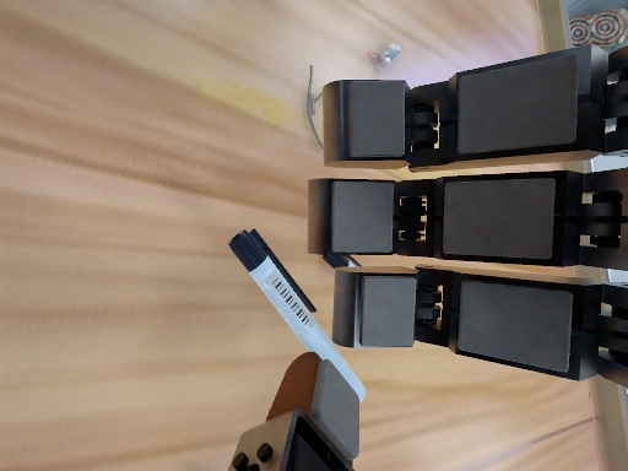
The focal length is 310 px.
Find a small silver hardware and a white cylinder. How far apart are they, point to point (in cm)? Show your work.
Small silver hardware: at (393, 53), depth ~ 22.8 cm
White cylinder: at (264, 268), depth ~ 11.2 cm
Gap in the image plane ~ 16.5 cm
Depth gap = 22.8 - 11.2 = 11.6 cm
Straight-line distance = sqrt(gap in the image plane**2 + depth gap**2) = sqrt(16.5**2 + 11.6**2) = 20.2 cm
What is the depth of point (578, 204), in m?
0.103
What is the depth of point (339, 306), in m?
0.118
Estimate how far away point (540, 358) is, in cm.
10.2
